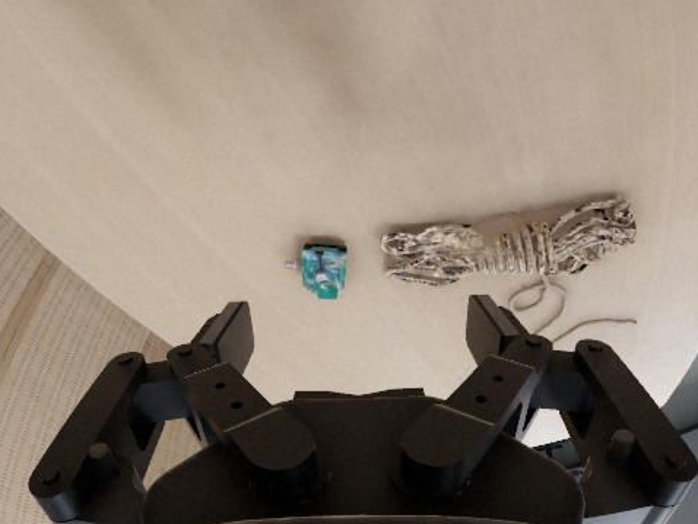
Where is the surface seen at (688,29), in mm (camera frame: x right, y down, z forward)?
(207, -149, 147)

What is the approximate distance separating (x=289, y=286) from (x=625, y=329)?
39.7 cm

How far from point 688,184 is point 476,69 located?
213 millimetres

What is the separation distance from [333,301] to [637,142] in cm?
29.0

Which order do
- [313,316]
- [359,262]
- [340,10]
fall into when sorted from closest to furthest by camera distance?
[340,10]
[359,262]
[313,316]

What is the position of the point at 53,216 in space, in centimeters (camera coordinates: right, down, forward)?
(-27.3, -4.5, 28.9)

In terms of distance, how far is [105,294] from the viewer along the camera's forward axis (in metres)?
0.373

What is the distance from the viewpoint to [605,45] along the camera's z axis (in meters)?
0.171

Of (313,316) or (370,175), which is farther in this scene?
(313,316)

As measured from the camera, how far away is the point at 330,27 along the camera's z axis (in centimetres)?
18.4

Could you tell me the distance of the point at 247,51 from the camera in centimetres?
19.5

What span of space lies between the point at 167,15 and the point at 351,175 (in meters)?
0.157

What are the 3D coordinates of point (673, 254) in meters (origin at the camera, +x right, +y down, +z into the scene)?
(0.318, -0.011, 0.291)

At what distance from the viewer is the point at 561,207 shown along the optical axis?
0.261 m

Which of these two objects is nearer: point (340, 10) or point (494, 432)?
point (494, 432)

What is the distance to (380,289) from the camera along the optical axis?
0.348m

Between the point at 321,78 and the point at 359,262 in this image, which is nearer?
the point at 321,78

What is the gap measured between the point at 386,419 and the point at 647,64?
0.840 feet

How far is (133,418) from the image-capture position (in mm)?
99

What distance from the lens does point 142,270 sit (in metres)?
0.341

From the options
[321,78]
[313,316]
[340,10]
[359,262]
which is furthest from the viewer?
[313,316]

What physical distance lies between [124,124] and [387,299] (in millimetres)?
264

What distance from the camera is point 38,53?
0.586 feet
